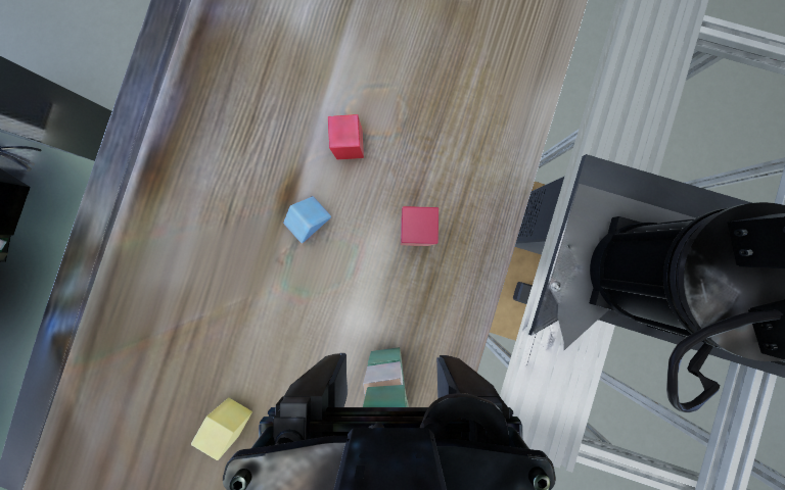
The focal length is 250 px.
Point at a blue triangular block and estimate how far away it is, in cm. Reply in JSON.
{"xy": [309, 212], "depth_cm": 24.9}
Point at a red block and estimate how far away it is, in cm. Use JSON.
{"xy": [420, 232], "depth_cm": 19.9}
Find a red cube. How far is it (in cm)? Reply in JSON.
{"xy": [345, 140], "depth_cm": 23.3}
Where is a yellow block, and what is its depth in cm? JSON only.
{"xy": [213, 431], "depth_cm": 22.7}
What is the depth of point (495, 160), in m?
0.26
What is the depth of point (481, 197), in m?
0.26
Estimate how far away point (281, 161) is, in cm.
26.5
